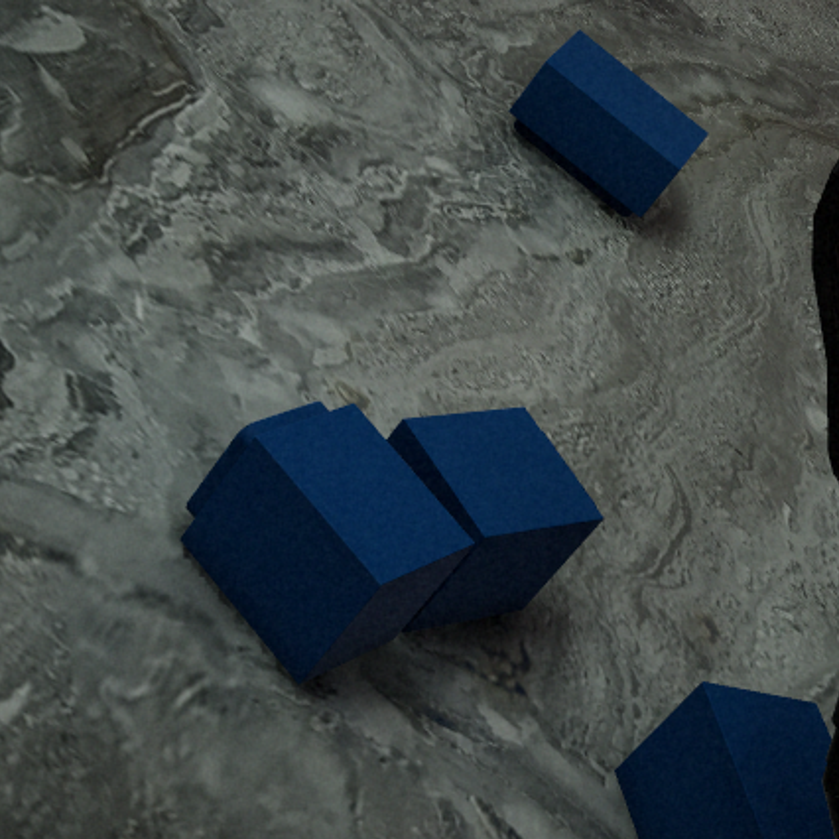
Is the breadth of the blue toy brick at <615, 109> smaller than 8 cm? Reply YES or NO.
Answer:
YES
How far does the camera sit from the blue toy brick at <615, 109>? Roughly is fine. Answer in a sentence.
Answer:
It's about 65 cm away.
